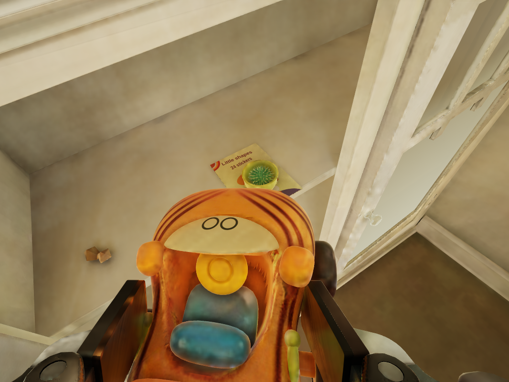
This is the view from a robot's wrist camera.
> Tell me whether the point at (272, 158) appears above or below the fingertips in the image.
The point at (272, 158) appears above the fingertips in the image.
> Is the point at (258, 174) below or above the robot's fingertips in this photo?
The point at (258, 174) appears above the robot's fingertips in the photo.
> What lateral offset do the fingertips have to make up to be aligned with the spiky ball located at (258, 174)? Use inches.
Should be 2.1 in to the right.
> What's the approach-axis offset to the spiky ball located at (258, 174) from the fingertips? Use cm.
I'd say 31.6 cm.
